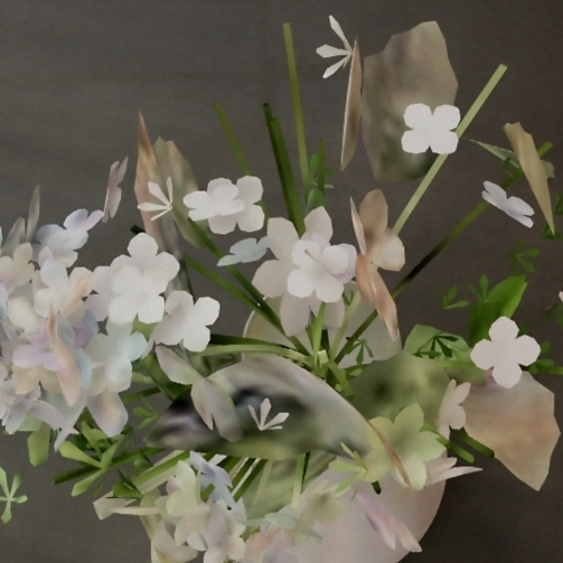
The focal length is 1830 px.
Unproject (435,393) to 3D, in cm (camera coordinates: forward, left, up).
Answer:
(58.7, -5.0, -3.6)

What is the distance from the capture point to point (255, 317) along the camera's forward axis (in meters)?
0.65

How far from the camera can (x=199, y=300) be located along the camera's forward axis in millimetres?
555

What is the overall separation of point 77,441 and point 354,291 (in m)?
0.12

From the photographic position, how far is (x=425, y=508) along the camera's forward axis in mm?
761

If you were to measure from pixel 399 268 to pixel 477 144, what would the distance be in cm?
35.9

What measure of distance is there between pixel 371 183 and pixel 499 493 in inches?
6.50

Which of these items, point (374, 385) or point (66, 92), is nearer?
point (374, 385)

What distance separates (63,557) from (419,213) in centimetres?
23.6

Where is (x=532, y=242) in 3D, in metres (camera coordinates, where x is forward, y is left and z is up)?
(0.881, -0.121, 0.019)

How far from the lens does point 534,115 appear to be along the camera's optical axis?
903 millimetres

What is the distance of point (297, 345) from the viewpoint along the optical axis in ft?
2.15

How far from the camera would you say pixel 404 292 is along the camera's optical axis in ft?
2.87

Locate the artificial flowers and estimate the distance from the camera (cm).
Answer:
(273, 430), 59.5 cm

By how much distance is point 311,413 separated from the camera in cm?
58.3

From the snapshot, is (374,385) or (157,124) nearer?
(374,385)

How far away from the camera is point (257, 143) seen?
2.960 ft

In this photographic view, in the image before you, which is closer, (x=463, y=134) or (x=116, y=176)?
(x=116, y=176)
